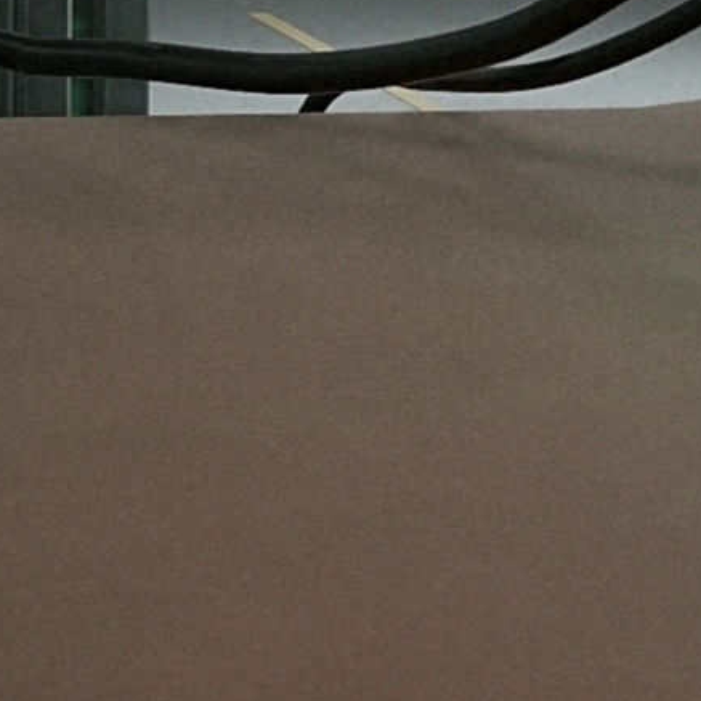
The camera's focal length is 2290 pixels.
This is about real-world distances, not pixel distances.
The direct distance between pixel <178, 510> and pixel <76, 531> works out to 0.6 inches.
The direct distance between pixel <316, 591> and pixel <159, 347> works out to 3.8 inches.
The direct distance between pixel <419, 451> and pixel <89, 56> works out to 9.7 inches.
